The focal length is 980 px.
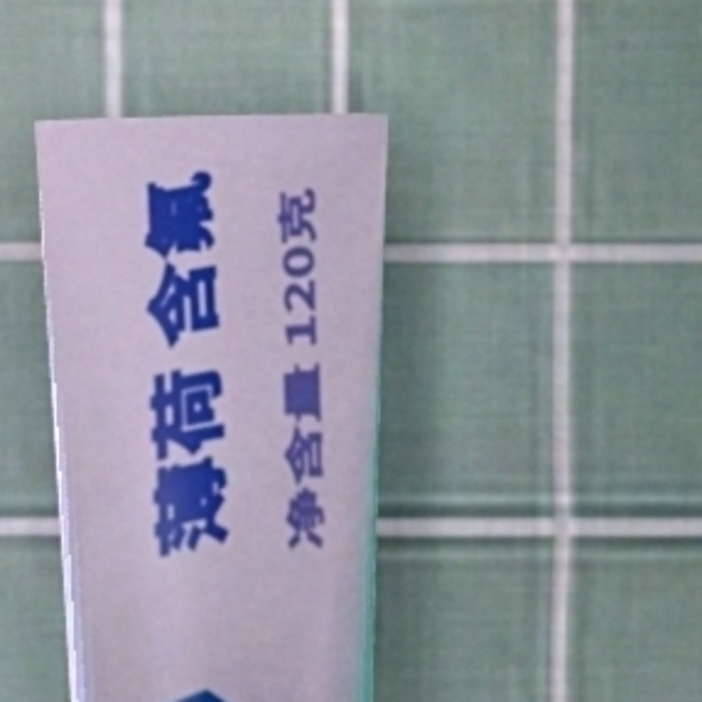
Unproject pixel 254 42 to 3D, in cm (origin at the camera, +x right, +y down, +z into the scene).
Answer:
(-1.7, -5.1, 17.8)

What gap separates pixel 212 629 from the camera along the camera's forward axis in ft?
0.394

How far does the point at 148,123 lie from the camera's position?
14.3 cm

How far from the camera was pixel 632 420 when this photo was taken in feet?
0.570

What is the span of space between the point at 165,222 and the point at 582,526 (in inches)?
3.42

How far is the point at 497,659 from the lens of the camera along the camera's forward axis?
16.6cm

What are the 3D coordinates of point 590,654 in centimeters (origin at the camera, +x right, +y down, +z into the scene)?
(4.1, 5.3, 16.7)

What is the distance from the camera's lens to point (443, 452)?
170 millimetres

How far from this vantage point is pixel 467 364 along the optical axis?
0.173m

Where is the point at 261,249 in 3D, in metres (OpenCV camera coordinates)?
(-0.013, -0.013, 0.139)

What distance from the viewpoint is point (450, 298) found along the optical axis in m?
0.174

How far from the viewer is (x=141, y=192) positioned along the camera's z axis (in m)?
0.140

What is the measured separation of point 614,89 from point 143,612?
121 mm

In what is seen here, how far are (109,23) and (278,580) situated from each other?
105mm

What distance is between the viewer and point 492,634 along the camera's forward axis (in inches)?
6.54
